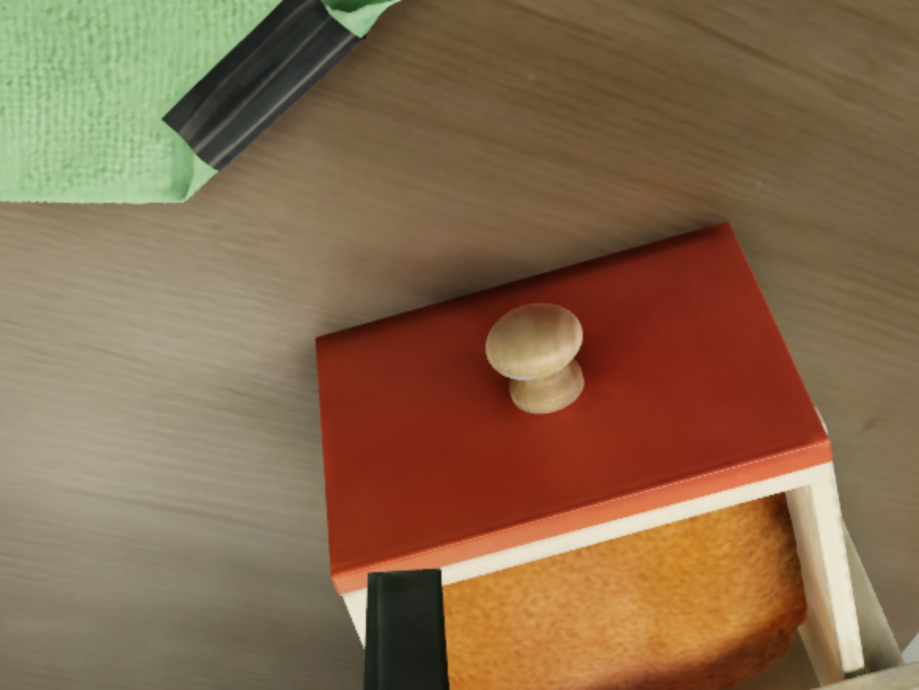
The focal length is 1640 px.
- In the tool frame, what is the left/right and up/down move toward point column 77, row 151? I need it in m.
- Move the gripper 0.106 metres to the left and 0.013 metres up.
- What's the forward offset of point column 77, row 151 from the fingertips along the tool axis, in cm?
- 23.6 centimetres.
